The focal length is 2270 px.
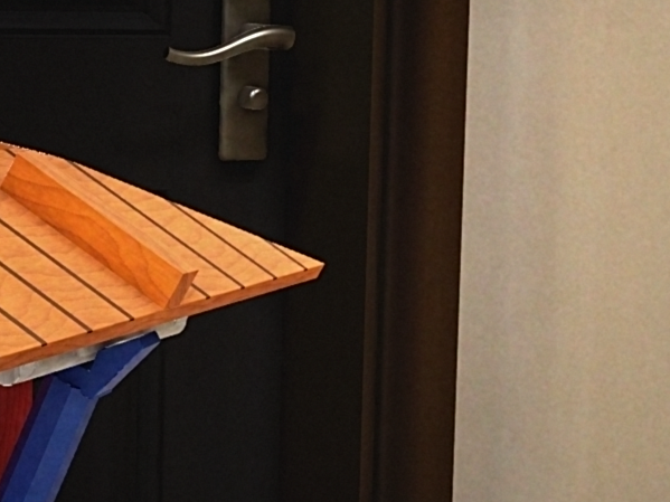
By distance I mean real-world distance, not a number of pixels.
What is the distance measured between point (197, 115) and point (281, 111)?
0.263 feet

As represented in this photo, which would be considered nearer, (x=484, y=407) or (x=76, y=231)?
(x=76, y=231)

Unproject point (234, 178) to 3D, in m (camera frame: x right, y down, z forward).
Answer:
(-0.083, -0.060, 1.871)

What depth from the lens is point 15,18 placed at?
5.753 feet

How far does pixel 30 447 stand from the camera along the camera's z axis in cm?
67.2

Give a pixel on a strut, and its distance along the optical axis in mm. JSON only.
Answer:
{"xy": [65, 404], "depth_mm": 666}

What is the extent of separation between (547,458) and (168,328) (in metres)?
1.27

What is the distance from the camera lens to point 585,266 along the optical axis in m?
1.94

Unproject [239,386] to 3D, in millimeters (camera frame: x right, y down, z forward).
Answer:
(-80, 113, 1899)

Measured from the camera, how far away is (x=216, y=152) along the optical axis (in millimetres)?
1859

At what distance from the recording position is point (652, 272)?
1.98 meters

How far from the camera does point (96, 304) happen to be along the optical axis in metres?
0.63

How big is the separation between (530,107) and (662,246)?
19.6 centimetres

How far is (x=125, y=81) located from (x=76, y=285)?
1.18 m

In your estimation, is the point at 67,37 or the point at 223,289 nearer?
the point at 223,289

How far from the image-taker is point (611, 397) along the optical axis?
1973 mm

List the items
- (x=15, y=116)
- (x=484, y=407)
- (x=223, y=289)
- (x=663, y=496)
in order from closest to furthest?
1. (x=223, y=289)
2. (x=15, y=116)
3. (x=484, y=407)
4. (x=663, y=496)

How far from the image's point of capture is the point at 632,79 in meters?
1.94
